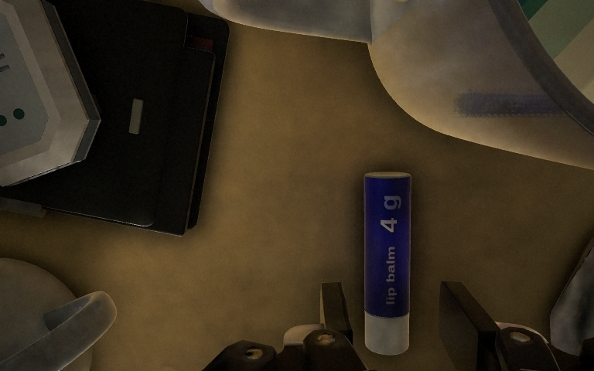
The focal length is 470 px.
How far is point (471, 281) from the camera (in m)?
0.187
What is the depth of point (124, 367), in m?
0.195
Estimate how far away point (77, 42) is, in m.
0.160
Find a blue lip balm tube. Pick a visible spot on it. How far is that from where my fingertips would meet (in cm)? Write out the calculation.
Where the fingertips would meet: at (388, 305), depth: about 16.5 cm
Blue lip balm tube: at (381, 271), depth: about 17.0 cm
Forward = object depth - fingertip depth = 17.0 - 16.5 = 0.5 cm
Right of the fingertips: about -0.2 cm
Down from the fingertips: about -1.1 cm
Distance = sqrt(forward^2 + right^2 + down^2) = sqrt(0.5^2 + (-0.2)^2 + (-1.1)^2) = 1.2 cm
